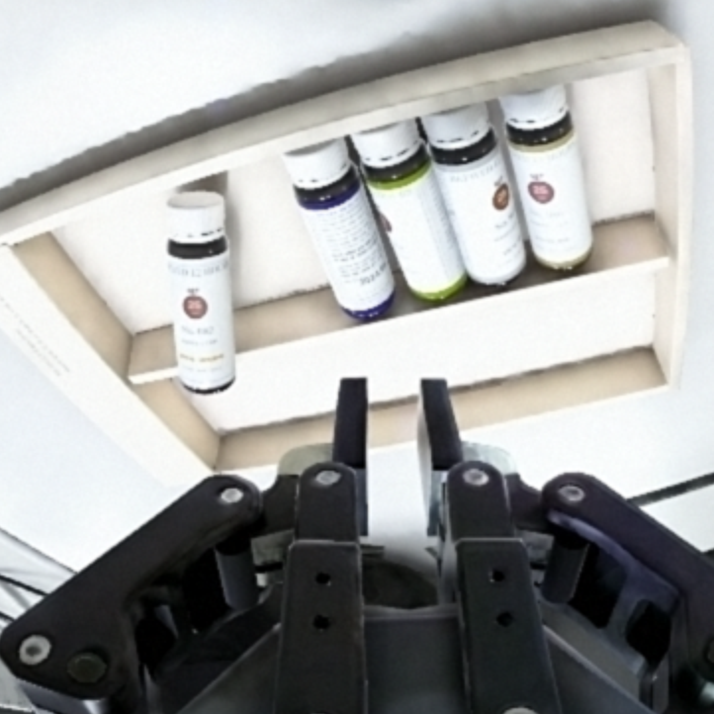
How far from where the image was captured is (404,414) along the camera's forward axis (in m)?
0.33

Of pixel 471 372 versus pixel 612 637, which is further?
pixel 471 372

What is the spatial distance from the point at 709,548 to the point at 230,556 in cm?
56.2

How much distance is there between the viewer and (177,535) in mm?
109

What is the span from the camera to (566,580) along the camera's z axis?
115 mm

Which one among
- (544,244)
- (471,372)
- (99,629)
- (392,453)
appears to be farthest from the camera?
(392,453)

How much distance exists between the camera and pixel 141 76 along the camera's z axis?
198 millimetres

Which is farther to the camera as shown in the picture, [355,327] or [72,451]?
[72,451]

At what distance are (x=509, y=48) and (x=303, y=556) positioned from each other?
169mm

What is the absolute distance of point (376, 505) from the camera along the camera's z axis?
0.43m

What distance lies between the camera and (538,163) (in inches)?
7.70

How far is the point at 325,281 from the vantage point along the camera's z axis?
270 mm

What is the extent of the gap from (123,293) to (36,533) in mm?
333

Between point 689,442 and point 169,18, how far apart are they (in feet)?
1.23

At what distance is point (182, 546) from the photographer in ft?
0.35

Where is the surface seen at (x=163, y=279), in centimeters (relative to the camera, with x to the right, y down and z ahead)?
(-8.4, -3.3, 27.0)

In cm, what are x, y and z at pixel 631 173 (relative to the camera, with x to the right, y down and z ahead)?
(10.6, -7.0, 22.4)
